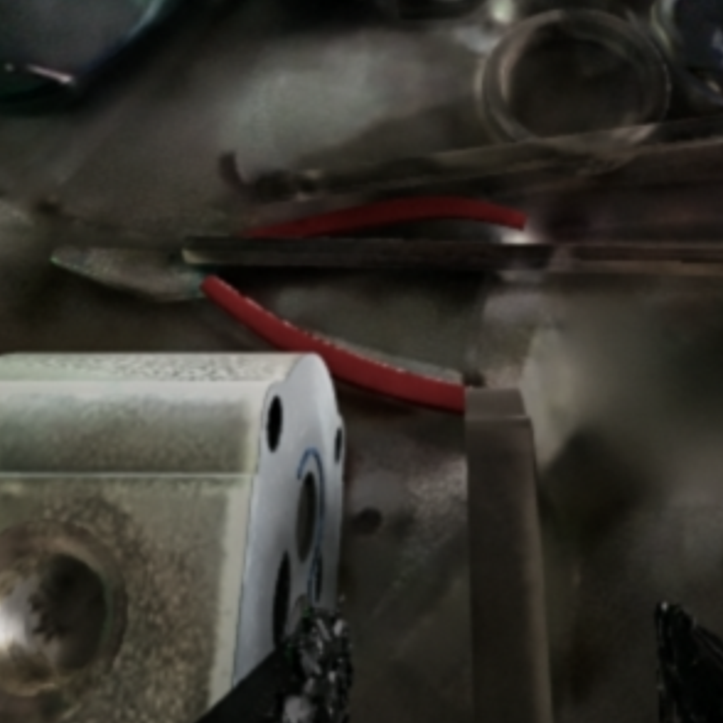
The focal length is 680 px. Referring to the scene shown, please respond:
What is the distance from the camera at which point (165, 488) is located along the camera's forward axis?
0.124 metres

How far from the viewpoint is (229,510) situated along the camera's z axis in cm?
12.1

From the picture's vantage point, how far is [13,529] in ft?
0.420

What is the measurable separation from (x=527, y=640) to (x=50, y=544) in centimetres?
8.0

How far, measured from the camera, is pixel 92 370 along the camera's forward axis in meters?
0.150

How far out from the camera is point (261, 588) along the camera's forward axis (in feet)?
0.423

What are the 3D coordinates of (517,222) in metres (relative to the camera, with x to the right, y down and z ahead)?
(0.051, -0.046, 0.209)

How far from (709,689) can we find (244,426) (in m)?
0.080

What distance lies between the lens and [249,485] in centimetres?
12.2

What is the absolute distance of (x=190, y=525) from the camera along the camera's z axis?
0.401 ft

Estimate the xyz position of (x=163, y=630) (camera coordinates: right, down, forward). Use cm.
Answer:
(-2.9, 4.0, 12.0)

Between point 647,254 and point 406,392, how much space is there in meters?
0.082

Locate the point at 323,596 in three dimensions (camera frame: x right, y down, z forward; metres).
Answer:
(-0.006, 0.055, 0.180)

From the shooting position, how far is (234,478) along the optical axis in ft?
0.401

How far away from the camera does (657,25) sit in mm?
208
